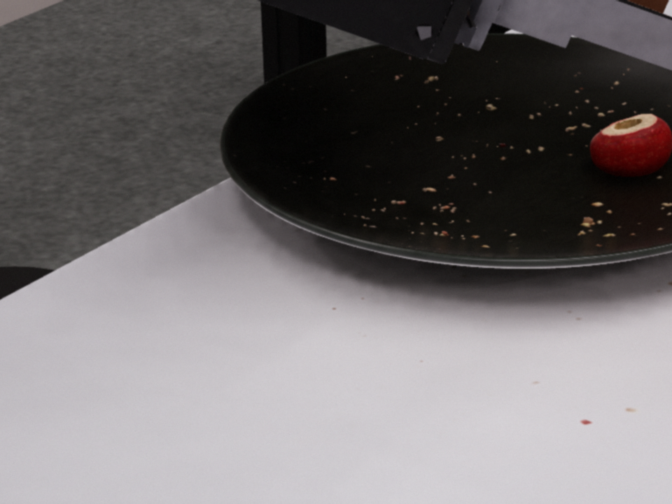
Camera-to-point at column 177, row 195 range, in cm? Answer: 227 cm
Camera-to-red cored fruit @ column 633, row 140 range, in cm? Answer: 74 cm
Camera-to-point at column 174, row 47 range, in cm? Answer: 268 cm
